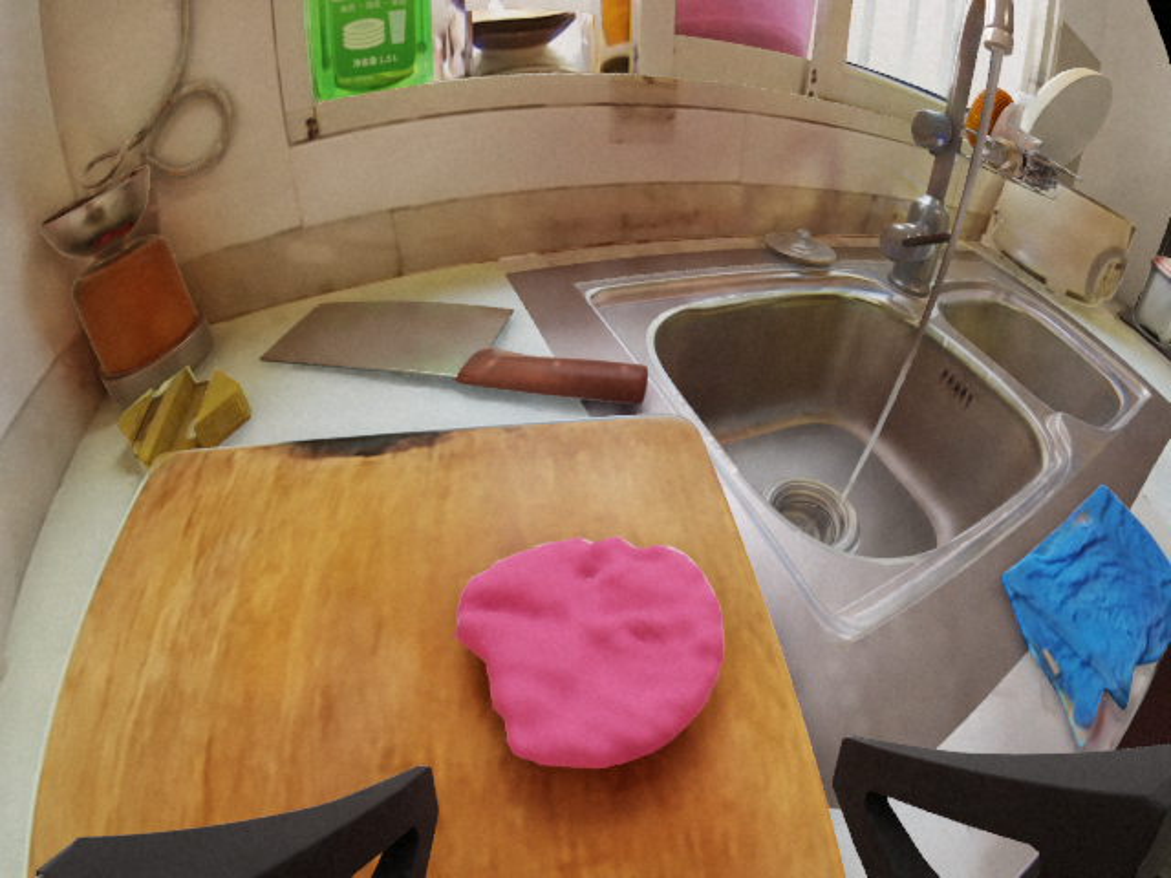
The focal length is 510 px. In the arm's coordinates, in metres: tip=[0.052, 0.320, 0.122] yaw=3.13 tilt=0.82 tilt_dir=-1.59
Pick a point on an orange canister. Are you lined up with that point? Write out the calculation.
Orange canister: at (123, 326)
Going straight down, the gripper lands at: (623, 810)
Error right in the image ≈ -0.367 m
Error up in the image ≈ 0.239 m
Image right, in the arm's axes = (cos(yaw), sin(yaw)) = (cos(3.13), sin(3.13)) = (-1.000, 0.012)
Image up, in the arm's axes = (-sin(yaw), cos(yaw)) = (-0.012, -1.000)
Move = error right * image right + error up * image up = -0.367 * (-1.000, 0.012) + 0.239 * (-0.012, -1.000) = (0.364, -0.243) m
Goal = tip + move = (0.052, 0.320) + (0.364, -0.243) = (0.416, 0.077) m
Length of the move = sqrt(0.364^2 + (-0.243)^2) = 0.438 m
Lined up (within 0.02 m)? 0.438 >= 0.02, so no
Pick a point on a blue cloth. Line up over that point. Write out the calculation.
Blue cloth: at (1106, 571)
Going straight down, the gripper lands at: (623, 810)
Error right in the image ≈ 0.322 m
Error up in the image ≈ 0.070 m
Image right, in the arm's axes = (cos(yaw), sin(yaw)) = (cos(3.13), sin(3.13)) = (-1.000, 0.012)
Image up, in the arm's axes = (-sin(yaw), cos(yaw)) = (-0.012, -1.000)
Move = error right * image right + error up * image up = 0.322 * (-1.000, 0.012) + 0.070 * (-0.012, -1.000) = (-0.323, -0.066) m
Goal = tip + move = (0.052, 0.320) + (-0.323, -0.066) = (-0.271, 0.254) m
Length of the move = sqrt((-0.323)^2 + (-0.066)^2) = 0.330 m
Lined up to begin with (within 0.02 m)? 0.330 >= 0.02, so no
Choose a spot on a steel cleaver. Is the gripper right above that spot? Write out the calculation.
Steel cleaver: at (418, 333)
Going straight down, the gripper lands at: (623, 810)
Error right in the image ≈ -0.134 m
Error up in the image ≈ 0.295 m
Image right, in the arm's axes = (cos(yaw), sin(yaw)) = (cos(3.13), sin(3.13)) = (-1.000, 0.012)
Image up, in the arm's axes = (-sin(yaw), cos(yaw)) = (-0.012, -1.000)
Move = error right * image right + error up * image up = -0.134 * (-1.000, 0.012) + 0.295 * (-0.012, -1.000) = (0.130, -0.297) m
Goal = tip + move = (0.052, 0.320) + (0.130, -0.297) = (0.182, 0.023) m
Length of the move = sqrt(0.130^2 + (-0.297)^2) = 0.324 m
Lined up (within 0.02 m)? 0.324 >= 0.02, so no
